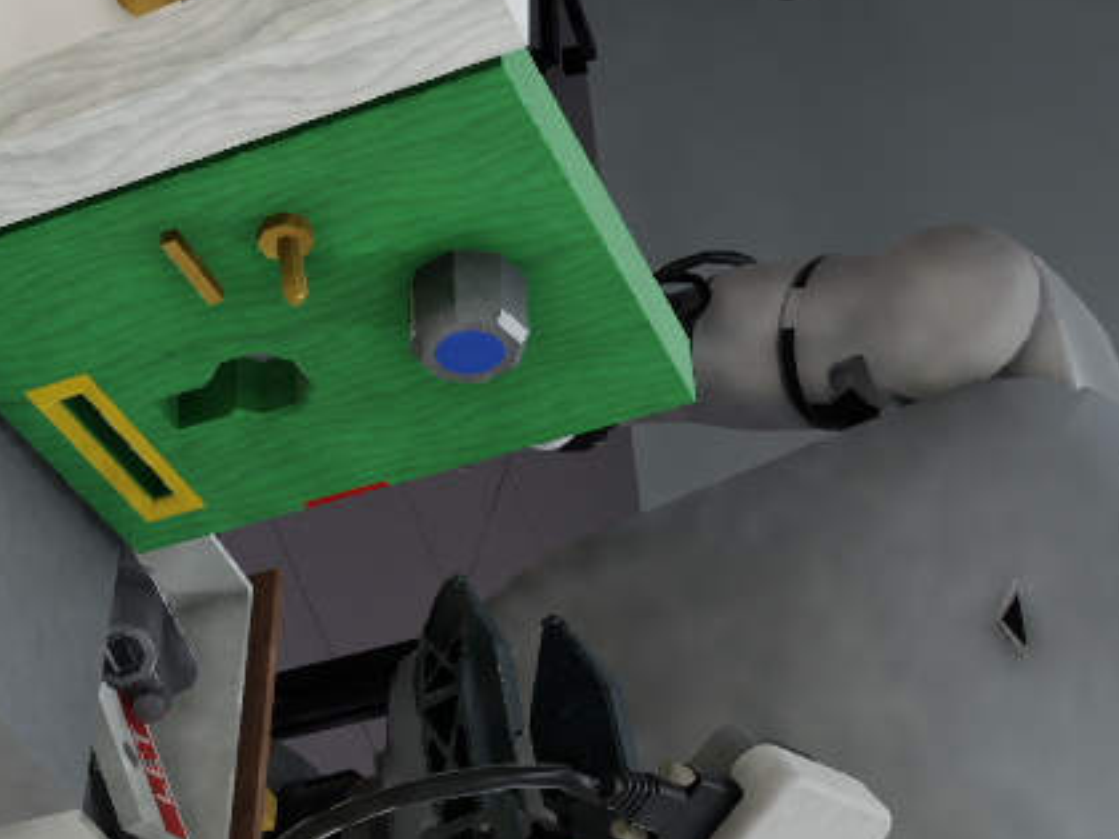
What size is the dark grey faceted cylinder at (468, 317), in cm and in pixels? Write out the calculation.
True size: about 3.1 cm
Opposite edges: (468, 250), (468, 382)
Size in the image = 382 - 250 = 132 px
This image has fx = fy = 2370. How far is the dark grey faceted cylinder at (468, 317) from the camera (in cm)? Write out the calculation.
Depth = focal length * true size / size in the image = 2370 * 3.1 / 132 = 55.7 cm
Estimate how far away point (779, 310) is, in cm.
90.1
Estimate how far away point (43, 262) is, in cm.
55.3
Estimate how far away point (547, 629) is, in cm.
66.7
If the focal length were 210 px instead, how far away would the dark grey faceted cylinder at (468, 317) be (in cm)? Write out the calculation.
Depth = focal length * true size / size in the image = 210 * 3.1 / 132 = 4.9 cm
